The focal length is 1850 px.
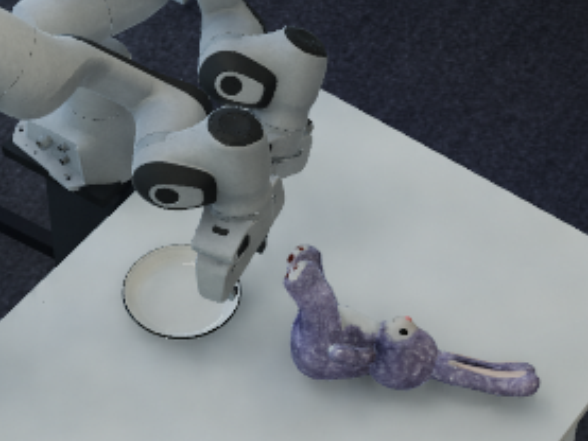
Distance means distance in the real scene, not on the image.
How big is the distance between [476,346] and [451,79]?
1495 mm

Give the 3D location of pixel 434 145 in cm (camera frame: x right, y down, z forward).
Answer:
(30.9, -16.6, 409.9)

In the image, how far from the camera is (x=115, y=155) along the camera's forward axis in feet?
9.70

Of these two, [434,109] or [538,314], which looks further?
[434,109]

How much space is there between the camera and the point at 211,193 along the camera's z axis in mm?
2378

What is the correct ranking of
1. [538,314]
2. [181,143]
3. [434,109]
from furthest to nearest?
1. [434,109]
2. [538,314]
3. [181,143]

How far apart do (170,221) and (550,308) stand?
61.8cm

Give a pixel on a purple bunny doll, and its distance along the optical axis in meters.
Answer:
[355,338], 2.708 meters

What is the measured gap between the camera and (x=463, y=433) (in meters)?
2.72

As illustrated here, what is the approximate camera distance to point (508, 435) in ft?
8.94

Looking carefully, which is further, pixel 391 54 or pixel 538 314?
pixel 391 54

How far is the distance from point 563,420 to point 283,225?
55.5cm

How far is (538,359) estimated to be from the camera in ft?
9.23

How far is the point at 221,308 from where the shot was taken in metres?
2.84

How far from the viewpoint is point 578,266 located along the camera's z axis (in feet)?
9.62

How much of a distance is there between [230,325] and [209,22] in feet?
1.52

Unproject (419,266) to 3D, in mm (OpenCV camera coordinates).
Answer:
(198, 72, 2923)

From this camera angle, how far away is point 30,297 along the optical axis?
2.86m
